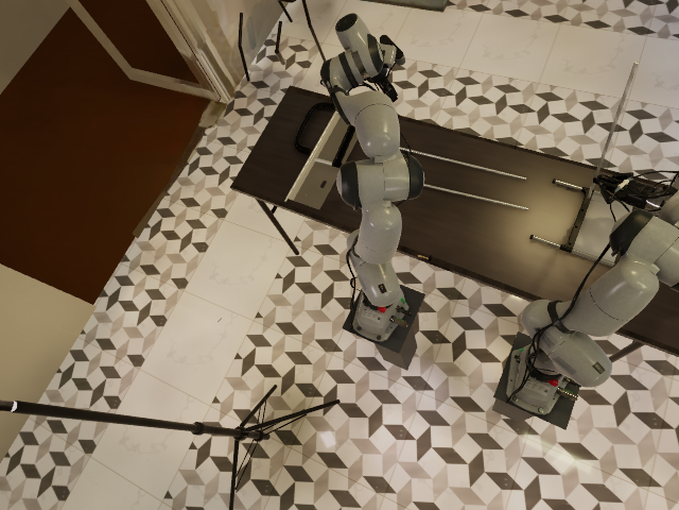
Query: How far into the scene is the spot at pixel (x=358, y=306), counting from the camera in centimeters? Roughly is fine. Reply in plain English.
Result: I'd say 172 centimetres.
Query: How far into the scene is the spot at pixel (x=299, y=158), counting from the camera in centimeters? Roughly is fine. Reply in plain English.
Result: I'd say 205 centimetres.
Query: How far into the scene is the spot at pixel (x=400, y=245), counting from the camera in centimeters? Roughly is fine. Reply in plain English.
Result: I'd say 180 centimetres.
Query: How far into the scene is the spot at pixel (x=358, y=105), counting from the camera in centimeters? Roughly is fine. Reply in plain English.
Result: I'd say 117 centimetres.
